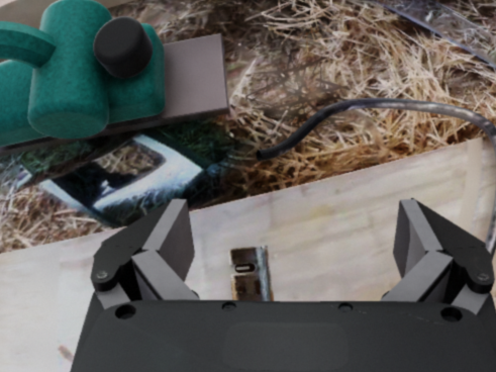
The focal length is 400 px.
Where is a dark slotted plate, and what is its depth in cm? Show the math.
Position in the image: (258, 289)
Edge pixels: (231, 276), (270, 272)
Apparent size = √((270 − 231)² + (276 − 272)²) = 39 px
True size ≈ 2.6 cm
Depth = focal length × true size ÷ apparent size = 400 × 2.6 ÷ 39 = 26.7 cm
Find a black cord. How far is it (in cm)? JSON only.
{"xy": [428, 106], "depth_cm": 30.8}
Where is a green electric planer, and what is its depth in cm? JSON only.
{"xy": [128, 76], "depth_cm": 29.1}
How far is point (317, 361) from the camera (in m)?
0.06
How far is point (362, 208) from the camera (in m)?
0.27
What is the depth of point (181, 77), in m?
0.35
